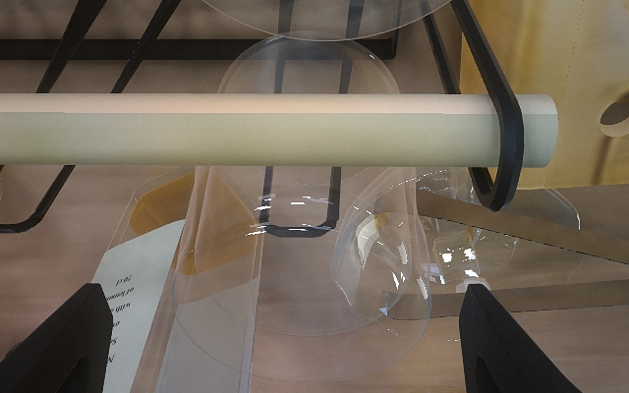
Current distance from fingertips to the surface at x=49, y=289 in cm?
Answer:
32.5
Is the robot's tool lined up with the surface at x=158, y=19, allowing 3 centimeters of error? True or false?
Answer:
False.
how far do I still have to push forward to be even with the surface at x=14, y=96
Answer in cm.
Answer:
0.6
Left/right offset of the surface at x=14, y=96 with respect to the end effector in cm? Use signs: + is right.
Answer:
-4.6
